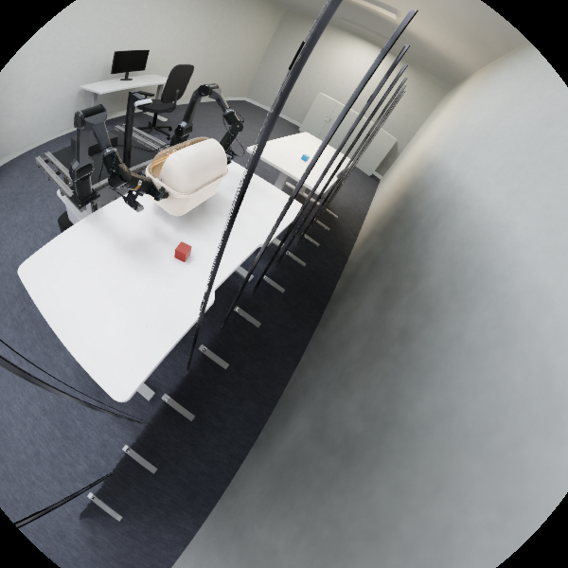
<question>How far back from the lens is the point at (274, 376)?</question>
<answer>1552 millimeters</answer>
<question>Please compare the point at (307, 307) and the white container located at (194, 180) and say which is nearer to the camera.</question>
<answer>the white container located at (194, 180)</answer>
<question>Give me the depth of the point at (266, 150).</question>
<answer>1781 millimeters</answer>
